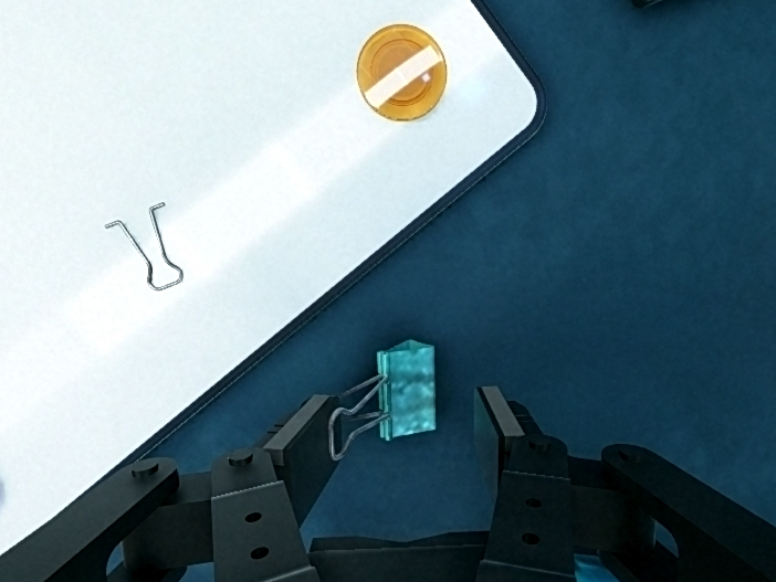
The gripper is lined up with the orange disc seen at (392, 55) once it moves 0.3 cm left and 11.6 cm up.
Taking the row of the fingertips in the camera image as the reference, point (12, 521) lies below it.
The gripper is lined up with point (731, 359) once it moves 13.0 cm right and 0.7 cm up.
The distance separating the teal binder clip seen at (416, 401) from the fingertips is 2.5 cm.
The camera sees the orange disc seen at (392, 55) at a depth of 15.6 cm.
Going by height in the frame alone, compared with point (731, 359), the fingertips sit lower.
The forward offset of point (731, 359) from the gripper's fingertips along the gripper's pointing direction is 4.1 cm.
